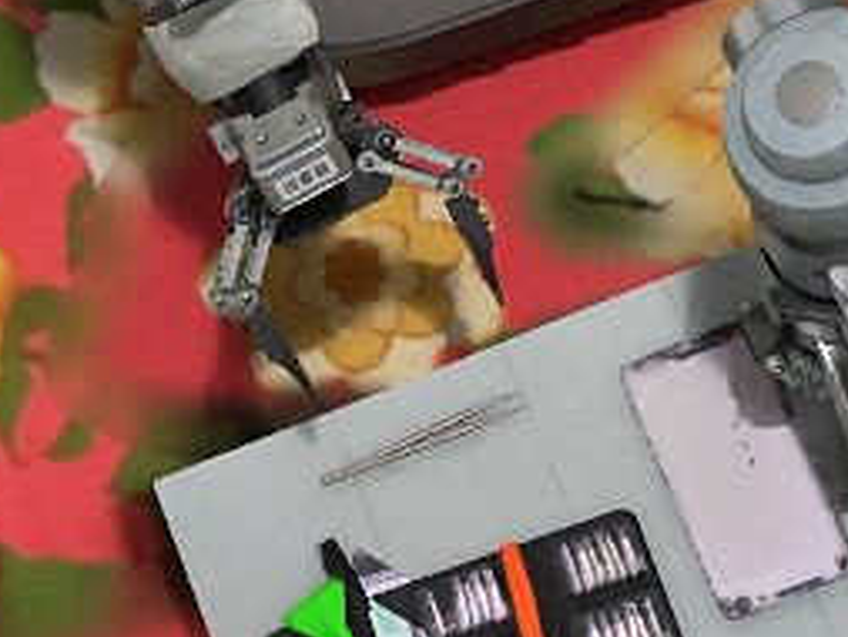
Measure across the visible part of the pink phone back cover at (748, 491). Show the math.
Real span ≈ 15.2 cm
Opposite edges: (684, 342), (794, 596)
Span in the image = √((794 − 684)² + (596 − 342)²) = 277 px
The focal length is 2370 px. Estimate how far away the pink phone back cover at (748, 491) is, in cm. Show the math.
Distance from the camera = focal length × real span / span in the image = 2370 × 15.2 / 277 = 130.1 cm
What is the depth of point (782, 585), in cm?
122.6
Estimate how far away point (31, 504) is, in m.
1.439
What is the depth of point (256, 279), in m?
1.145
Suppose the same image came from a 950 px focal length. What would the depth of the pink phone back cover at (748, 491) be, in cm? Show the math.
Distance from the camera = focal length × real span / span in the image = 950 × 15.2 / 277 = 52.1 cm
